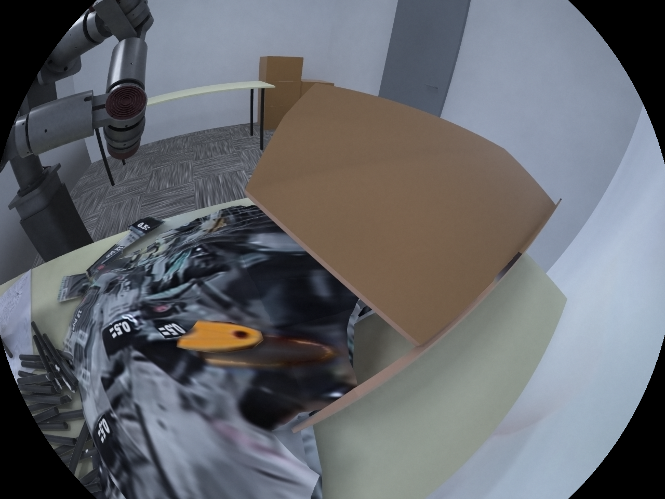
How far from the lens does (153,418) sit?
13.5 cm

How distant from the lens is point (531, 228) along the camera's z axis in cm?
21.5

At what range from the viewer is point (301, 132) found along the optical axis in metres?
0.142

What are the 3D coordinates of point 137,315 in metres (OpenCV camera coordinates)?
(-0.235, 0.079, 0.209)

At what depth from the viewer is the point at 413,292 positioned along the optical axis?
109mm

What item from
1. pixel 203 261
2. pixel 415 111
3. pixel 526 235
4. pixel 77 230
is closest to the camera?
pixel 526 235

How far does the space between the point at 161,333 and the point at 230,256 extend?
0.441ft

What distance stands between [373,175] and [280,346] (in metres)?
0.163

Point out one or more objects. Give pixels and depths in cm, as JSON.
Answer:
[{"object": "brown cardboard box", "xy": [469, 205], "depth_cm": 18.1}, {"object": "printed plastic packet", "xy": [264, 403], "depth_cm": 16.3}]

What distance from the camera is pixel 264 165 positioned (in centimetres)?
12.4

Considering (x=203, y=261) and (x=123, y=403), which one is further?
(x=203, y=261)

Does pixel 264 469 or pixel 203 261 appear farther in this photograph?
pixel 203 261

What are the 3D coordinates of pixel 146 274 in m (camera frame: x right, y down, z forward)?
(-0.278, 0.038, 0.276)

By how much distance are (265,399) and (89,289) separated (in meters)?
0.371

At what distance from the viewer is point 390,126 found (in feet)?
0.638

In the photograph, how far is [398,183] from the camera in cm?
16.1

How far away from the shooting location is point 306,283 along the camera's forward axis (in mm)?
256

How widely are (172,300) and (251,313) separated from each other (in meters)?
0.119
